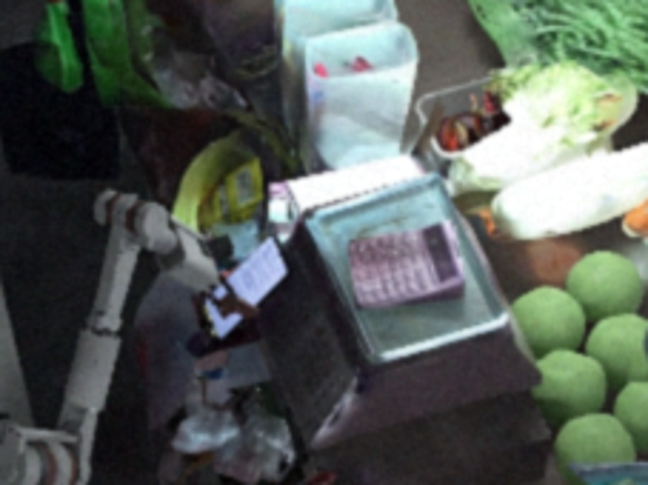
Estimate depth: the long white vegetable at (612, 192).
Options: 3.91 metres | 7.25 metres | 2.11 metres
3.91 metres

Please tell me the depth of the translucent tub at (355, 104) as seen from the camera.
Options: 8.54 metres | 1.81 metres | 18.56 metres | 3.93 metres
3.93 metres

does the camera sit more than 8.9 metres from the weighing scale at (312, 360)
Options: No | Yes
No

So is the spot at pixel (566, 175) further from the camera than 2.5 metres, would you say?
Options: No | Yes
Yes

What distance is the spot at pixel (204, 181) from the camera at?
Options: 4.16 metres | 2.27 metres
4.16 metres

